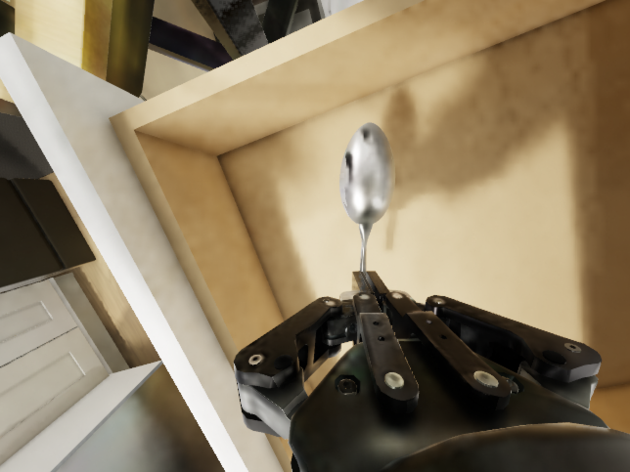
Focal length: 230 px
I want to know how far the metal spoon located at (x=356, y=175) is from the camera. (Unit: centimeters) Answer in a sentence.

The metal spoon located at (x=356, y=175) sits about 14.2cm away.

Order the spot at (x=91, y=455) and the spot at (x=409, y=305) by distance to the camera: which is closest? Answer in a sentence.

The closer one is the spot at (x=409, y=305).

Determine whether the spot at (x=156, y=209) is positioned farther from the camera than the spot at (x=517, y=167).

no

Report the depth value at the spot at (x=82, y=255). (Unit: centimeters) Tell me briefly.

Around 106.2cm.

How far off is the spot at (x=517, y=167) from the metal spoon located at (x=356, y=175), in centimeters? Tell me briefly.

About 22.7cm apart.

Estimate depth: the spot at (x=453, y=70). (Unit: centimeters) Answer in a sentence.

That's 24.5cm.

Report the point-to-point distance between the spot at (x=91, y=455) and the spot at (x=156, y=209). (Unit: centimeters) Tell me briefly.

Approximately 91.8cm.

